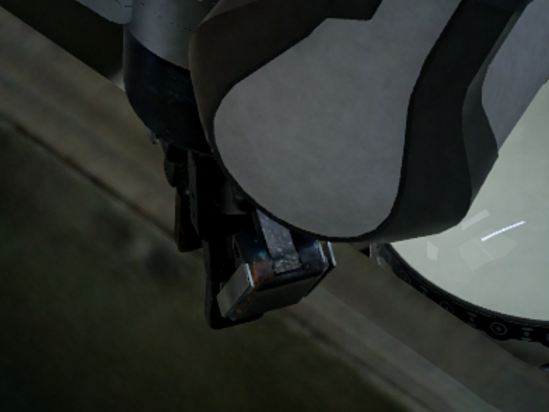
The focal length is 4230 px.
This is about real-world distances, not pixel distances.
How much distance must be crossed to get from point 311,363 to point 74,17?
321 millimetres

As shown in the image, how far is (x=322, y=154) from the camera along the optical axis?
4.158 feet

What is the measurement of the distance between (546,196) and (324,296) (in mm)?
261

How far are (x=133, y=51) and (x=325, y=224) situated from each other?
0.612 ft

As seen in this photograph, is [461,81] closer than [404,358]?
Yes

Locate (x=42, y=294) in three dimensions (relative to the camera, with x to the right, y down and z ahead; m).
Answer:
(-0.094, 0.036, 1.708)

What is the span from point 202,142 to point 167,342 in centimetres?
21.5

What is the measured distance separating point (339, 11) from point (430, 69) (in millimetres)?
31

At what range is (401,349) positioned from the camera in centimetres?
160.1

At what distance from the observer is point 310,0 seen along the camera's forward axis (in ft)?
4.064

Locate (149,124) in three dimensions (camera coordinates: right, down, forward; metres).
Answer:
(-0.044, -0.029, 1.477)

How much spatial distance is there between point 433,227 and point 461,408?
294mm

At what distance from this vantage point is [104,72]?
192.2cm

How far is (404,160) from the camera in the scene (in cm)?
126.2

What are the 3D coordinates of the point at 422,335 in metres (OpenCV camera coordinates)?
(0.056, 0.049, 1.605)

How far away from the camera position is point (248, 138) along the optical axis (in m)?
1.279

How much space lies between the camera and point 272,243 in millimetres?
1486

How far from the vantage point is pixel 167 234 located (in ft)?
5.355

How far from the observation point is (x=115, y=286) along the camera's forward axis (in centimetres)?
167.2
